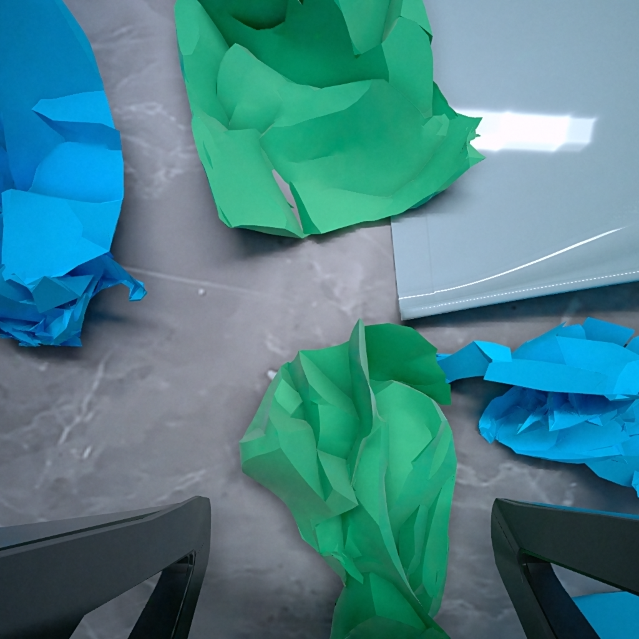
**How far away does point <412, 427> sit from the point where this was shot?**
110 millimetres

**Less than 160 millimetres between the lens and the blue paper scrap @ <580, 395>?**
yes

**How much farther away does point <574, 264> sit than point <337, 513>?**
22 millimetres

**what depth is the green paper scrap @ <364, 503> at**
100 millimetres

**Point <450, 105> is less than 300 millimetres from camera, true?**
yes

**Based on this photo, what's the distance between point <412, 427> and the green paper scrap @ <364, 503>?**
24 millimetres

**Point <420, 312> — depth?**
112 millimetres

